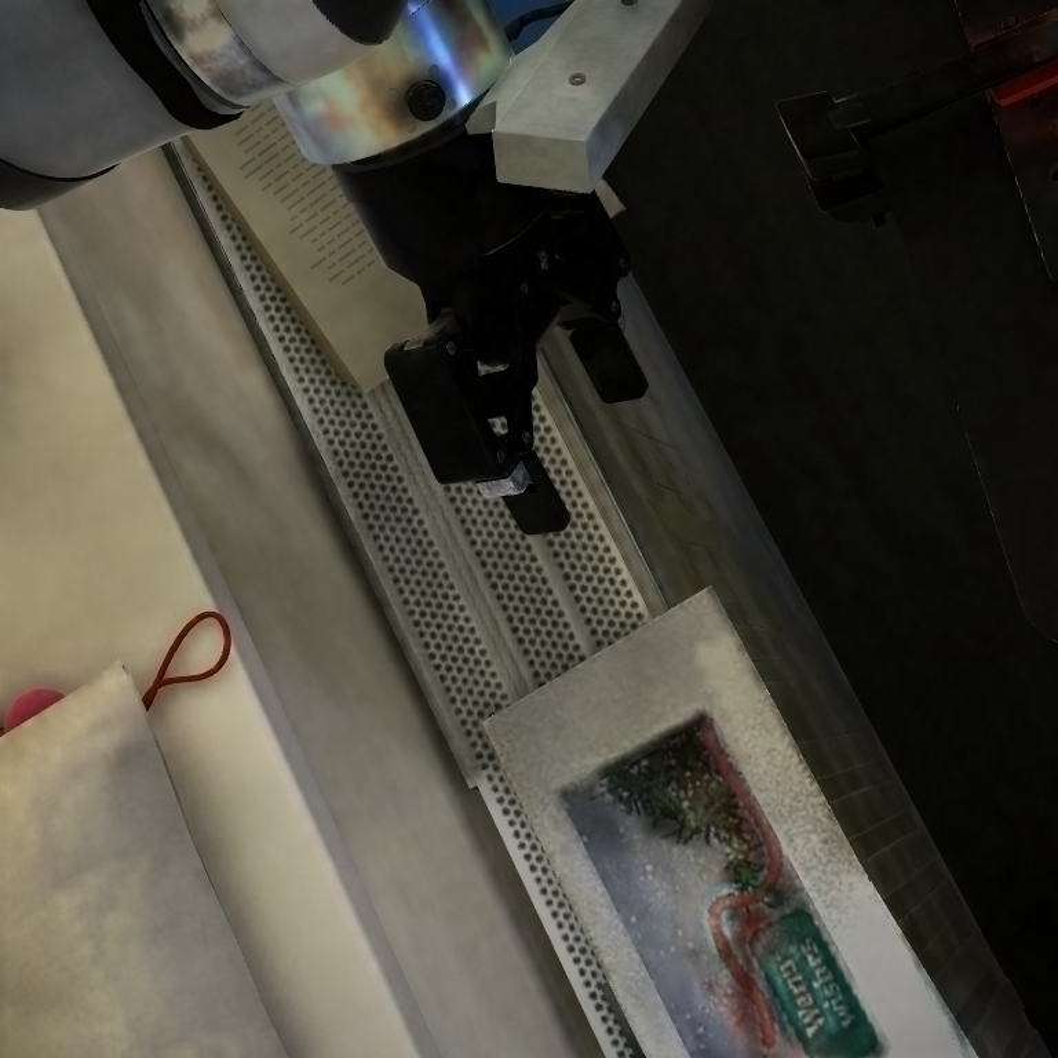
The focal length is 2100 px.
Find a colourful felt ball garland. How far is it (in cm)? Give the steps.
Location: (210, 672)
Edge pixels: (169, 649), (201, 680)
Size in the image = √((201 - 169)² + (680 - 649)²) = 45 px
Actual size ≈ 1.7 cm
Depth = focal length · actual size / size in the image = 2100 · 1.7 / 45 = 79.3 cm
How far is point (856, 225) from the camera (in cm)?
145.6
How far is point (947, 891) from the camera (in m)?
1.229
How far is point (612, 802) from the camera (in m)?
0.917
